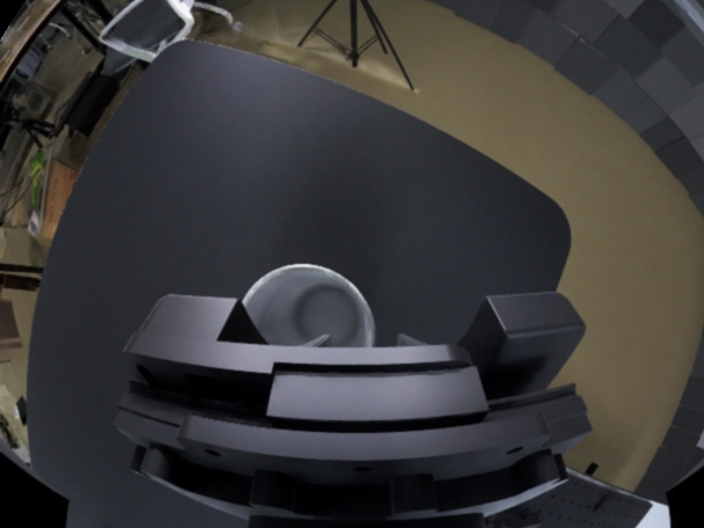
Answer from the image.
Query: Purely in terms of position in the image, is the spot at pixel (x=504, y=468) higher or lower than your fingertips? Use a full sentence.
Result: The spot at pixel (x=504, y=468) is lower in the image.
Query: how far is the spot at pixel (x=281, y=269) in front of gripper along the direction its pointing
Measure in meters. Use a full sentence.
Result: Counting only the direction the gripper points, the spot at pixel (x=281, y=269) is ahead of the jaw tips by 0.027 meters.
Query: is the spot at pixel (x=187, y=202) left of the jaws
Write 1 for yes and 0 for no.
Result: 1
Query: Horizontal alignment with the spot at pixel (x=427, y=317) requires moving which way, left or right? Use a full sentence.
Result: For alignment with the spot at pixel (x=427, y=317), the direction of travel is right.
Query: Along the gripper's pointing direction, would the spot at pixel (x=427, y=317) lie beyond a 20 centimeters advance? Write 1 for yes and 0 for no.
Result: 0
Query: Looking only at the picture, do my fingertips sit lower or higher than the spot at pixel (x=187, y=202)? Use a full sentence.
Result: In the picture, the fingertips appear lower than the spot at pixel (x=187, y=202).
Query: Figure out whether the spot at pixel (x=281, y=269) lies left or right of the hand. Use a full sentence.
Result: Aligning the TCP with the spot at pixel (x=281, y=269) requires a shift to the left.
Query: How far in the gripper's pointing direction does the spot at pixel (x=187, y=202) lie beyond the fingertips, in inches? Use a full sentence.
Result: The gripper's remaining advance to be level with the spot at pixel (x=187, y=202) is 7.0 inches.
